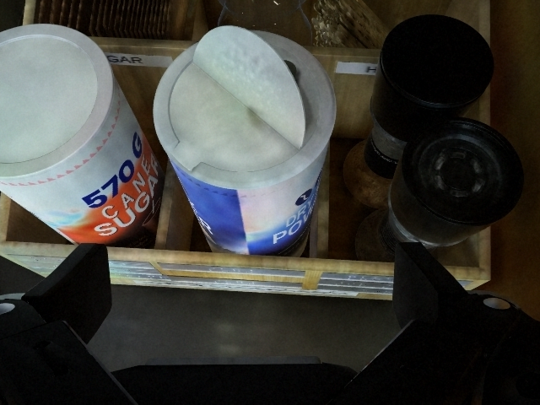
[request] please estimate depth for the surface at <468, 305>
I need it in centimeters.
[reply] 9.7
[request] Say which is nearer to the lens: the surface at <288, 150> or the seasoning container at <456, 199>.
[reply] surface at <288, 150>
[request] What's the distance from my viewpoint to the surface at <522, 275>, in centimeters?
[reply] 25.4
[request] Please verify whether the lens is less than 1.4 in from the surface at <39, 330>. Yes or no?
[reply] no
